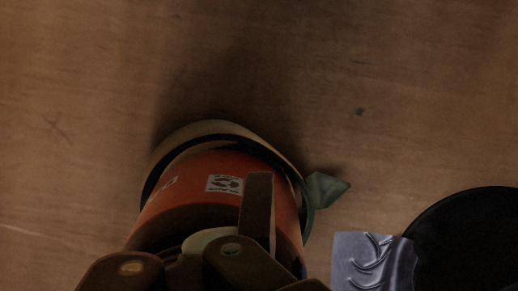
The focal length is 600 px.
Q: how far up or down should you move the gripper, in its own frame, to line up on the ring in inches? No need to be exact. Don't use digits.
A: two inches down
Q: For the TCP to reach the surface at (403, 7), what translation is needed in the TCP frame in inches? No need to be exact. Don't use digits.
A: one inch right, then one inch up, then five inches forward
Q: How far is the surface at (12, 289) from my fingertips in inches? No need to be exact. Don't use digits.
A: ten inches
Q: For this image, determine the depth of the ring. I need it in inches. No need to be exact. Don't use digits.
A: eleven inches
